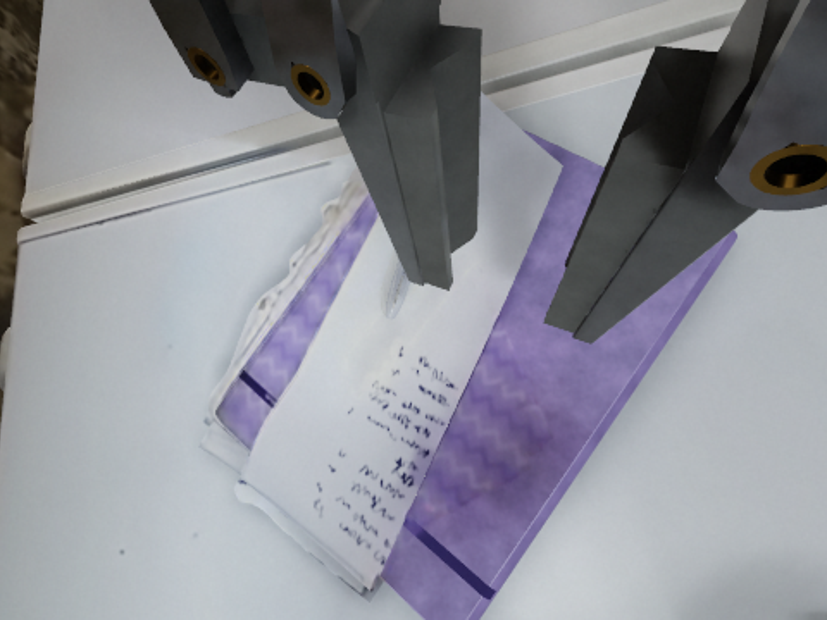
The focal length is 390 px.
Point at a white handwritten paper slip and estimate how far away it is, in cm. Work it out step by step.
Position in the image: (348, 467)
Endpoints: (334, 299), (475, 364)
Size in the image = √((475 − 334)² + (364 − 299)²) = 155 px
Actual size ≈ 7.6 cm
Depth = focal length × actual size / size in the image = 390 × 7.6 / 155 = 19.1 cm
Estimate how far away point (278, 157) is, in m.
0.256
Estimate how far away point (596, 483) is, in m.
0.179
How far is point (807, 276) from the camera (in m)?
0.178
